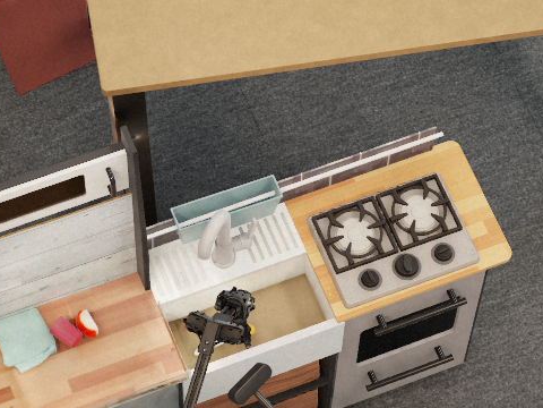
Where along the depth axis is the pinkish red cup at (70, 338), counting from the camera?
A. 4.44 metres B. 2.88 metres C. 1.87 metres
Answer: A.
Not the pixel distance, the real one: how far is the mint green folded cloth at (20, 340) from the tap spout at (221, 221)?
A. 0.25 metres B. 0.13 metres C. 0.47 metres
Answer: C.
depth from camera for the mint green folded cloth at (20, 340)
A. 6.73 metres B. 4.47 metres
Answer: B.
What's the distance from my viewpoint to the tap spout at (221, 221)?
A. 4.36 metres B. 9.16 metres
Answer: A.
